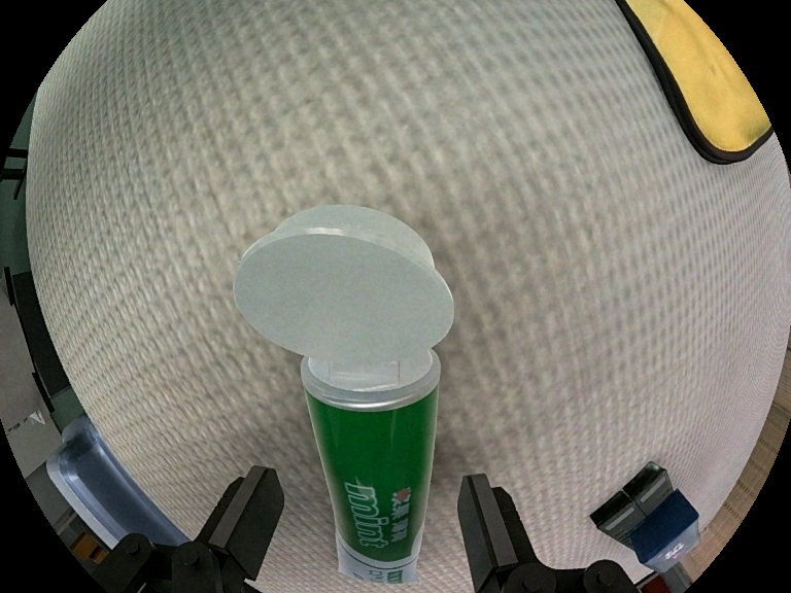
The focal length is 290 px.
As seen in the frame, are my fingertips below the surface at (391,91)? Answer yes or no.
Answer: Yes.
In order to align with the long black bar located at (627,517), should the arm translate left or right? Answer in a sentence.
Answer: For alignment with the long black bar located at (627,517), the direction of travel is right.
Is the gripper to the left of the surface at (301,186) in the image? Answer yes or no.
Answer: No.
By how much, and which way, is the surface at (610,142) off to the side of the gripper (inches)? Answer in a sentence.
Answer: To line the gripper up with the surface at (610,142), it needs to move 3.8in to the right.
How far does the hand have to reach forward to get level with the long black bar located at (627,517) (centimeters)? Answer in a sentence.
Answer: Ignoring sideways offset, the long black bar located at (627,517) is ahead of the fingertips along the gripper's axis by 1.3cm.
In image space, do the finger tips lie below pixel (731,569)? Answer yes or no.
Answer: No.
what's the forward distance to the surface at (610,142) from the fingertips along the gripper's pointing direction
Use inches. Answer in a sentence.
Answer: Moving straight along its axis, the tool tip reaches the level of the surface at (610,142) after 1.1in.
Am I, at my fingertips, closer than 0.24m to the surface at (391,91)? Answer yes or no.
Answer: Yes.
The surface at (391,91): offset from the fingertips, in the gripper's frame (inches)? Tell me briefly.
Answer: Go 0.3in to the right, 5.3in up and 1.0in forward.
